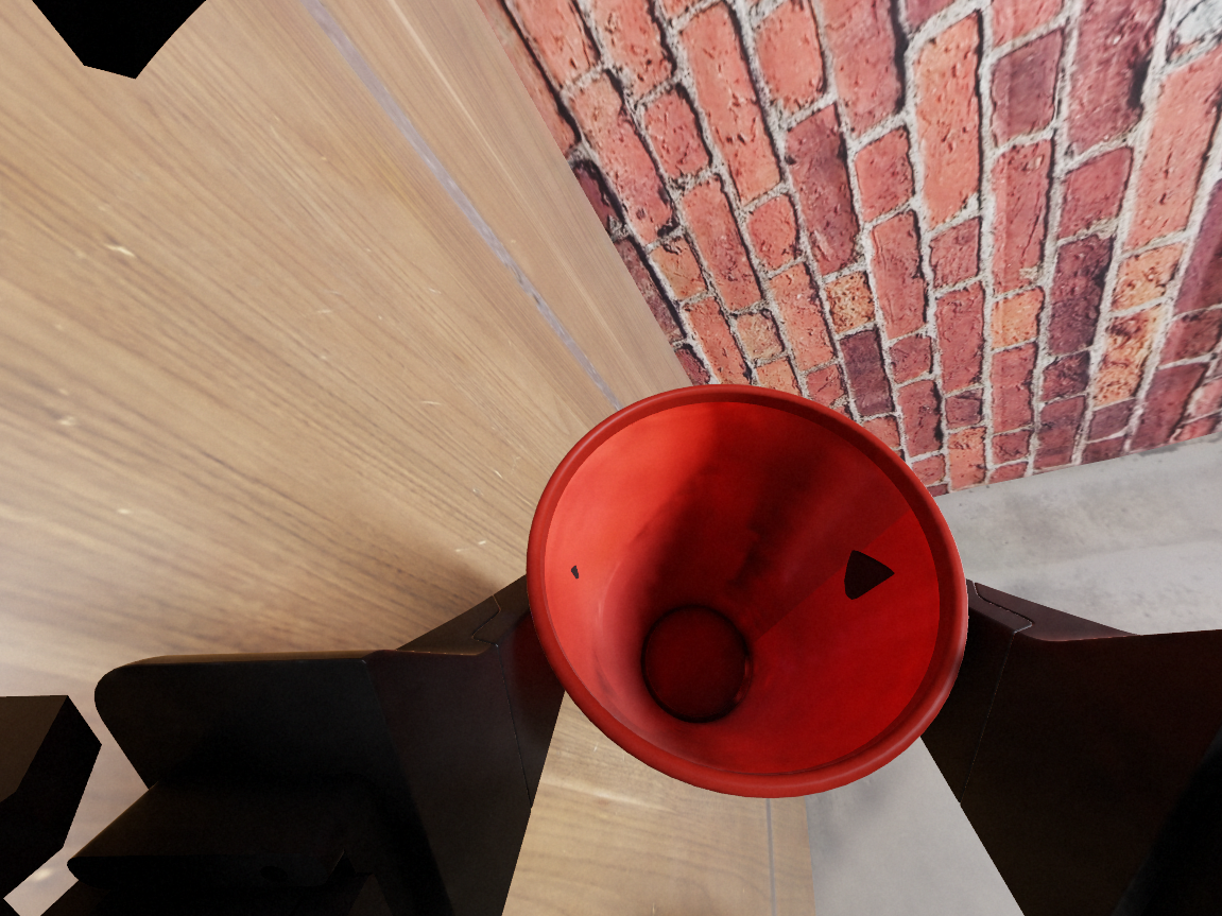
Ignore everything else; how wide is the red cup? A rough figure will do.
7 centimetres.
